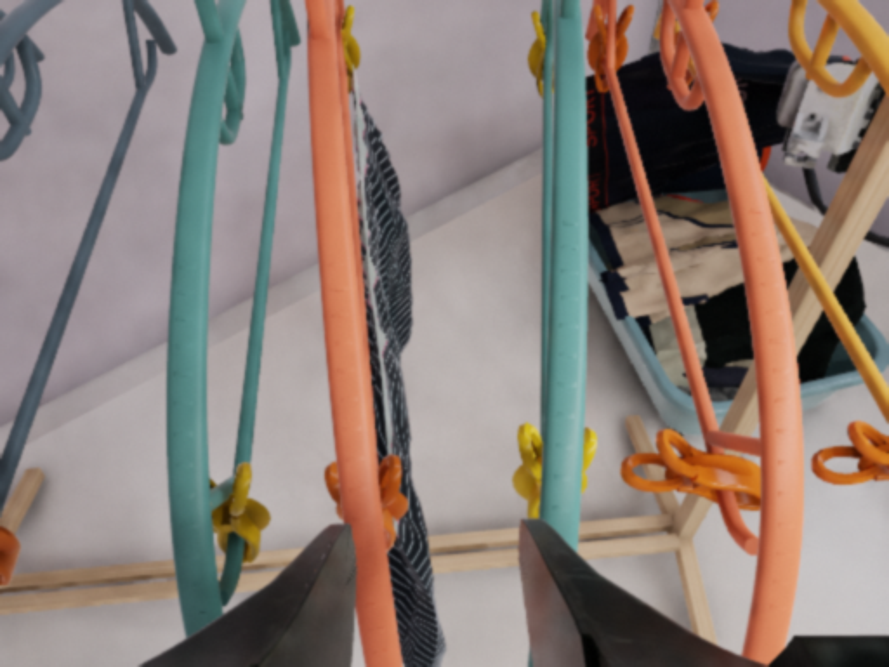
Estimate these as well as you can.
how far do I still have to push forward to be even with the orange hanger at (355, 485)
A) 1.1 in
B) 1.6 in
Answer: A) 1.1 in
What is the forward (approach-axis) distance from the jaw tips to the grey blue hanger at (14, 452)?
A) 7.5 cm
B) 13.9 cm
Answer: A) 7.5 cm
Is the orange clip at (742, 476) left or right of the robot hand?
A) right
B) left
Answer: A) right
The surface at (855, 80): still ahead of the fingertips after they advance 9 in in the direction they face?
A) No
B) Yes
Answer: A) No
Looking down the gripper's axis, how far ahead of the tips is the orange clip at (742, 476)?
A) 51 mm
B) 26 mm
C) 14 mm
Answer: A) 51 mm
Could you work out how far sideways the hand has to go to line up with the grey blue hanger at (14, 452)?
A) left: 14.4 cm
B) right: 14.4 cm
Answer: A) left: 14.4 cm
